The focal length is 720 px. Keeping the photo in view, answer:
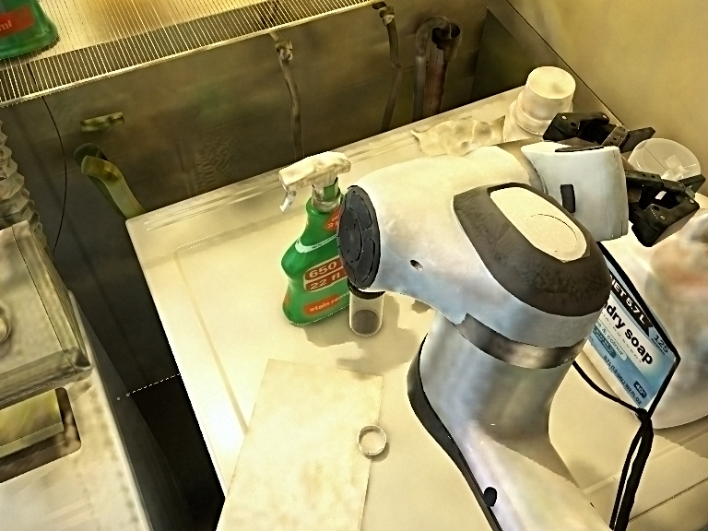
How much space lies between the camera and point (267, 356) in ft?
2.958

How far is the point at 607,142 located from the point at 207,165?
971 millimetres

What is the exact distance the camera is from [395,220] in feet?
1.463

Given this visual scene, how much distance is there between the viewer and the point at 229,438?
2.744ft

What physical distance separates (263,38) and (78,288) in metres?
0.685

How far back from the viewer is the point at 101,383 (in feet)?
3.202

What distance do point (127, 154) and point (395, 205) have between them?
0.993 m

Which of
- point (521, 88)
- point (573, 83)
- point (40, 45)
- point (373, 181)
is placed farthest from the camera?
point (521, 88)

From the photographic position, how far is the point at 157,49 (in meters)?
1.182

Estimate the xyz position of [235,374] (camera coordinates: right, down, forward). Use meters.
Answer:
(-0.146, 0.134, 0.886)

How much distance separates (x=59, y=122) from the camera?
1208mm

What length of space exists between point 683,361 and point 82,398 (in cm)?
73.8

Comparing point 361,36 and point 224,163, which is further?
point 224,163

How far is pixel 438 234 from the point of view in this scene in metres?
0.443

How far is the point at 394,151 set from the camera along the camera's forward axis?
1104 millimetres

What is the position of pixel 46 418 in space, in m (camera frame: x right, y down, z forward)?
(-0.397, 0.198, 0.930)

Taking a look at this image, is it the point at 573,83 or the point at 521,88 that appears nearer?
the point at 573,83
